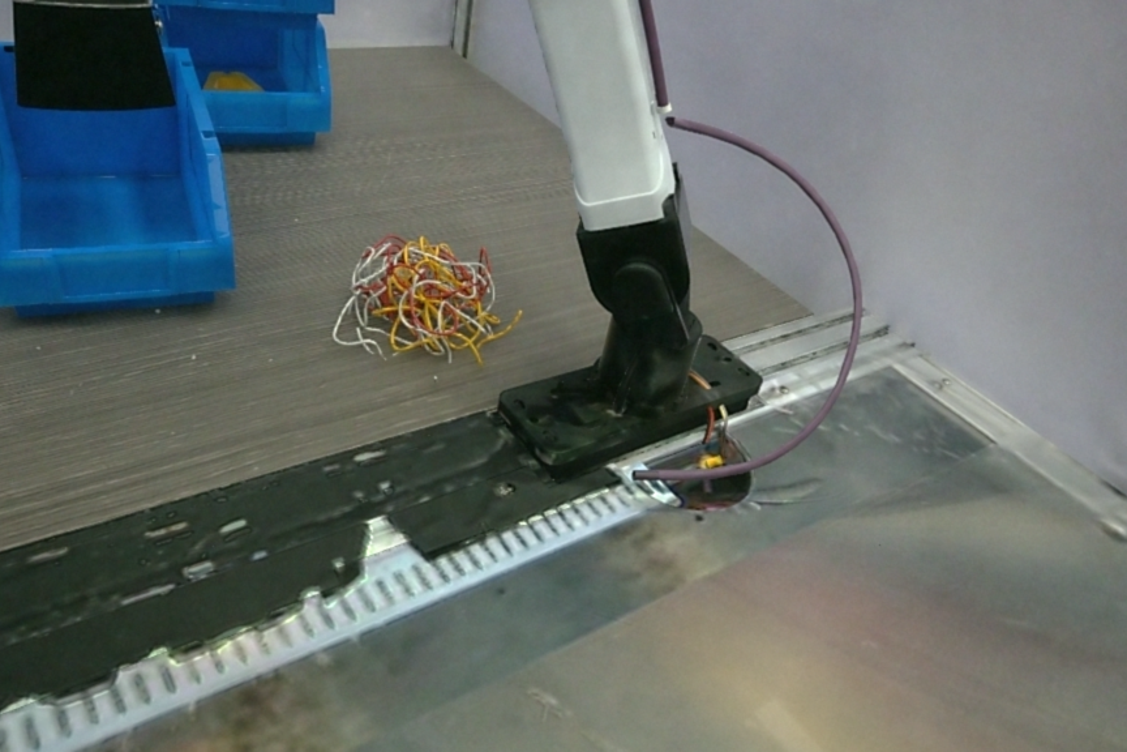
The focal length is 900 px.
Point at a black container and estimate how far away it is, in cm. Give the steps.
Location: (110, 45)
Edges: (88, 110), (92, 8)
Span in the image = √((92 − 88)² + (110 − 8)²) = 102 px
Real span ≈ 6.5 cm
Depth = focal length × real span / span in the image = 900 × 6.5 / 102 = 57.4 cm
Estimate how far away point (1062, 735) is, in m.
0.490
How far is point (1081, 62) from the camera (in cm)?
65.3
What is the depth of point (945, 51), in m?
0.732
